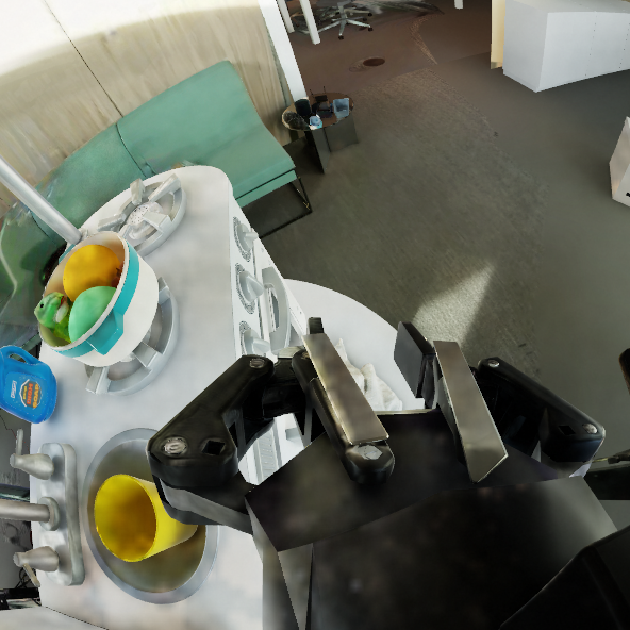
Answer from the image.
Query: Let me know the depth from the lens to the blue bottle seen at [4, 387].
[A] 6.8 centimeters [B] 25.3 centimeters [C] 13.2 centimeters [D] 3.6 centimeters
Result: [B]
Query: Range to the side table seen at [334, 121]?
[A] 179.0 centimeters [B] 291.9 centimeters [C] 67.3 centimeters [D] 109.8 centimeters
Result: [A]
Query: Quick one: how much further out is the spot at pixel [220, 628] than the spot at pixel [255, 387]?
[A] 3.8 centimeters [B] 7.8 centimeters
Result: [B]
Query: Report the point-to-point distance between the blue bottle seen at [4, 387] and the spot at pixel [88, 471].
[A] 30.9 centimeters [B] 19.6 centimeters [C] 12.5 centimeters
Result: [C]
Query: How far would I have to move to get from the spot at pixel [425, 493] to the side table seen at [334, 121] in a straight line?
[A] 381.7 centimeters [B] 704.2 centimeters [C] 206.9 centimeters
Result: [C]
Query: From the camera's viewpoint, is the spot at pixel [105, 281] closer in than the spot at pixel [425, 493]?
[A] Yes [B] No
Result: [B]
